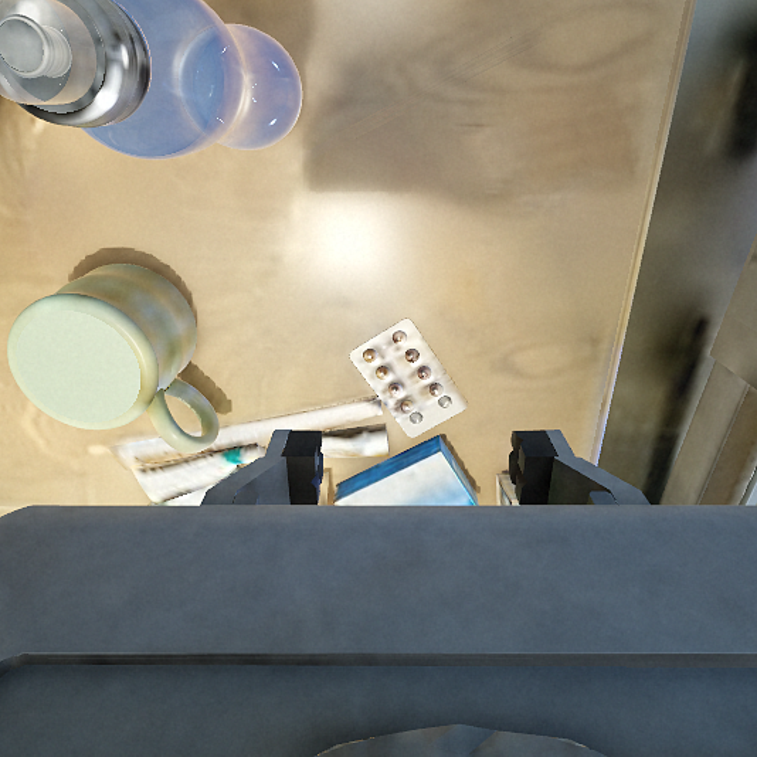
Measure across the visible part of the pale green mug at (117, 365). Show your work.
Physical size ≈ 12.2 cm
Edges: (103, 429), (141, 266)
Size in the image = sqrt((141 - 103)^2 + (429 - 266)^2) = 167 px
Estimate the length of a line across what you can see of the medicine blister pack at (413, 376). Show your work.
Physical size ≈ 5.9 cm
Edges: (380, 399), (438, 360)
Size in the image = sqrt((438 - 380)^2 + (399 - 360)^2) = 70 px
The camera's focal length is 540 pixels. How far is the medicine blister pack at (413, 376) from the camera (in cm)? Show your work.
Distance from the camera = focal length * physical size / size in the image = 540 * 5.9 / 70 = 45.5 cm
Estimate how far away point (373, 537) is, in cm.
11.1
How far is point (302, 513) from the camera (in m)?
0.118
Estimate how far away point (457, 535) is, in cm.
11.1
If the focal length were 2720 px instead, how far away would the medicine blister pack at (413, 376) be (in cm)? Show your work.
Distance from the camera = focal length * physical size / size in the image = 2720 * 5.9 / 70 = 229.3 cm
